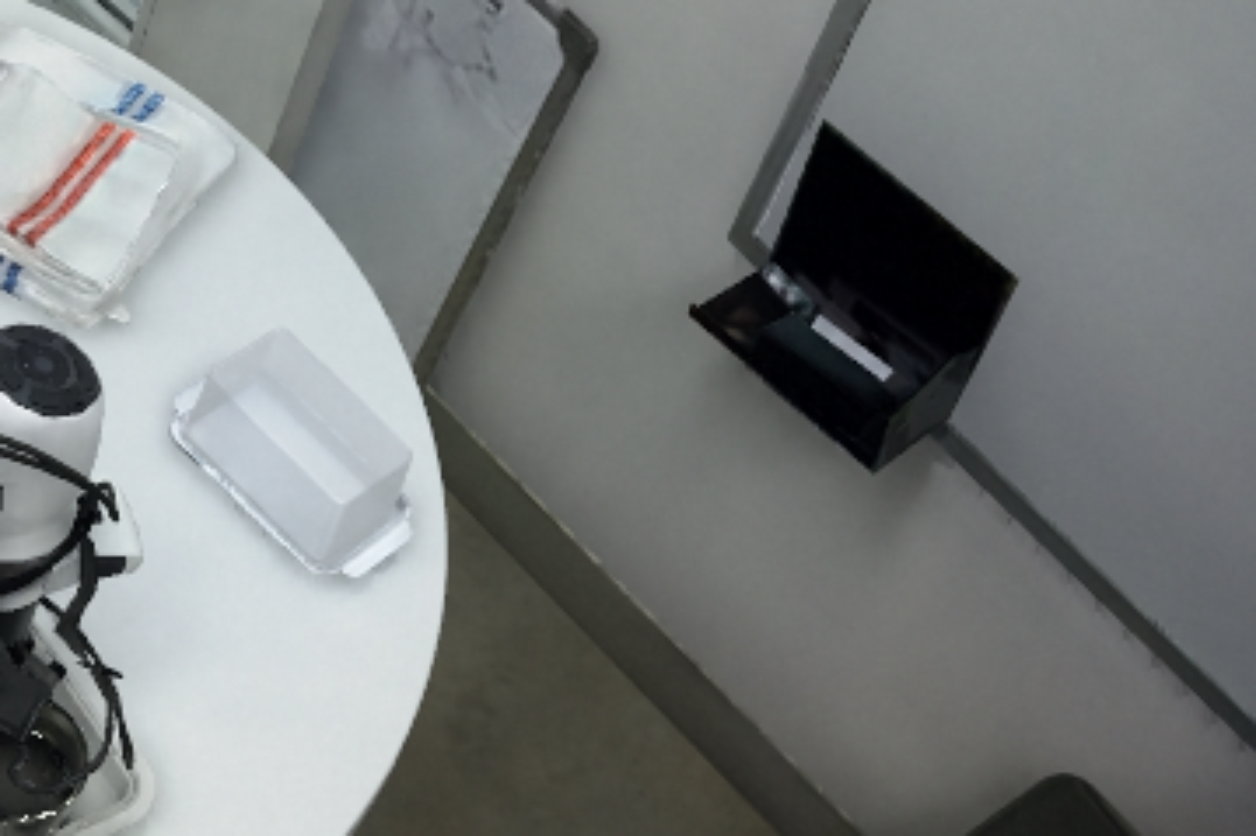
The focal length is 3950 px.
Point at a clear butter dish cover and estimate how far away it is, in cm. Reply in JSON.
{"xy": [306, 494], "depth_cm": 262.7}
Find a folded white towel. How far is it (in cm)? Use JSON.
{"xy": [190, 180], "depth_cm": 282.7}
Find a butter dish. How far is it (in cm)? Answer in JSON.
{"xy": [348, 564], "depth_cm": 265.3}
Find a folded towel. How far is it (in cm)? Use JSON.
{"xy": [43, 204], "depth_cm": 275.2}
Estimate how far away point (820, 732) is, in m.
3.410
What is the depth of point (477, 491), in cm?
362.3
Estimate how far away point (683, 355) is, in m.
3.333
